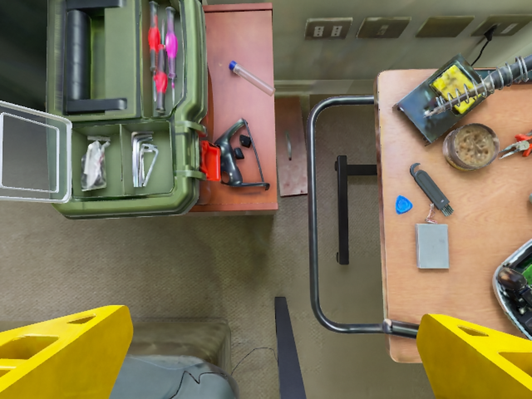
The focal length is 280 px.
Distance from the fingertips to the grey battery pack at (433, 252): 0.367 m.
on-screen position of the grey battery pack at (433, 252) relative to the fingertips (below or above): Above.
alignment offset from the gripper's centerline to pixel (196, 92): 0.098 m left, 0.057 m up.
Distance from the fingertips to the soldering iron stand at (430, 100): 0.409 m.
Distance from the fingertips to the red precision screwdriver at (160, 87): 0.357 m.
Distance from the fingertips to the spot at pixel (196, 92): 0.327 m.
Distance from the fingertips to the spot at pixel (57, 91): 0.414 m.
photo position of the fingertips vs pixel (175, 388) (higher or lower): Higher.
